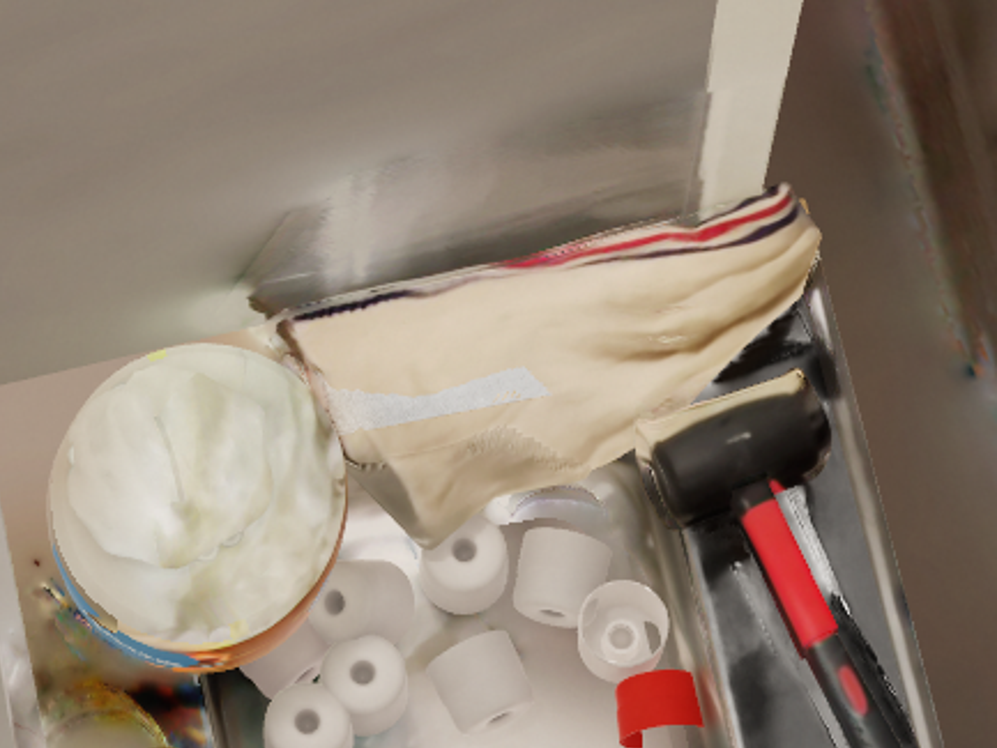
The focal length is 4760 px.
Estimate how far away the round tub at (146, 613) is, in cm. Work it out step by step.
Physical size ≈ 21.2 cm
Edge pixels: (125, 651), (271, 359)
Size in the image = √((271 − 125)² + (651 − 359)²) = 326 px
Distance = focal length × physical size ÷ size in the image = 4760 × 21.2 ÷ 326 = 309.5 cm
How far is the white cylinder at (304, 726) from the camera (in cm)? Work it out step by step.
Physical size ≈ 5.8 cm
Edge pixels: (264, 726), (351, 726)
Size in the image = 351 − 264 = 87 px
Distance = focal length × physical size ÷ size in the image = 4760 × 5.8 ÷ 87 = 317.3 cm
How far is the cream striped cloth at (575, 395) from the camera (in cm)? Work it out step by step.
Physical size ≈ 14.7 cm
Edge pixels: (538, 258), (595, 469)
Size in the image = √((595 − 538)² + (469 − 258)²) = 219 px
Distance = focal length × physical size ÷ size in the image = 4760 × 14.7 ÷ 219 = 319.5 cm
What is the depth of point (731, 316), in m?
3.164
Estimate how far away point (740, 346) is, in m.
3.157
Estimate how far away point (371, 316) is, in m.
3.179
